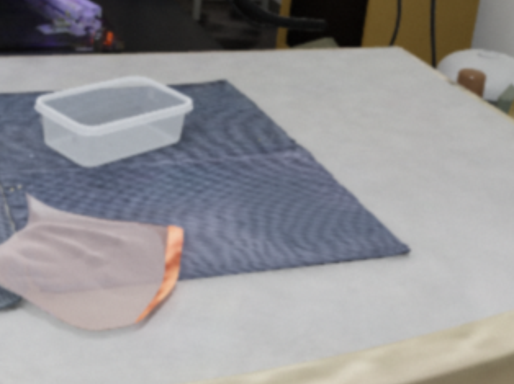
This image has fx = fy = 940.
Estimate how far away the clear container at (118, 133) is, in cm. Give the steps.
Actual span ≈ 15.8 cm
Edges: (44, 136), (191, 103)
Span in pixels = √((191 − 44)² + (136 − 103)²) = 151 px
Distance from the camera = focal length × actual span ÷ span in pixels = 940 × 15.8 ÷ 151 = 98.4 cm
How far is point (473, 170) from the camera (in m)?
1.010
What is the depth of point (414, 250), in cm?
83.7
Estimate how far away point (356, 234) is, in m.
0.853
